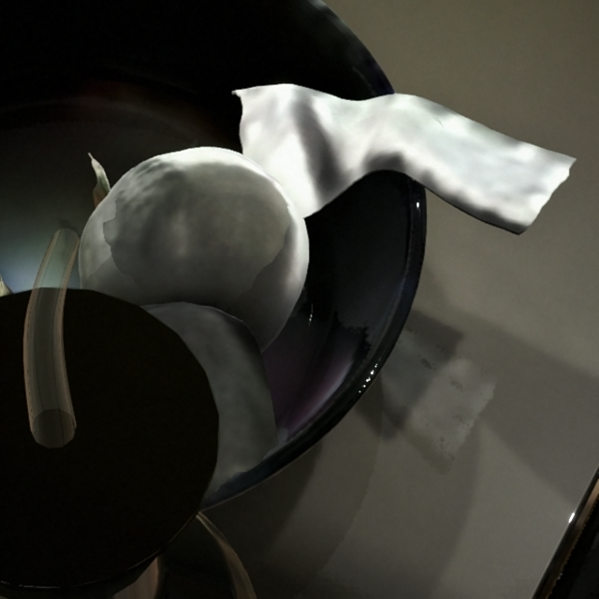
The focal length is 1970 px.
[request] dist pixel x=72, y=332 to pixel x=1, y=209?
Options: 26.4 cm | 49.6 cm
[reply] 26.4 cm
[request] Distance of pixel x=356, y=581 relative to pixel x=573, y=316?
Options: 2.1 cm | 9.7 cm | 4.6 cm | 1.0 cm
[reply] 9.7 cm
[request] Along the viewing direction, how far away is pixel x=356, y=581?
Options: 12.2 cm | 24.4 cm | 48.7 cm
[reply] 48.7 cm
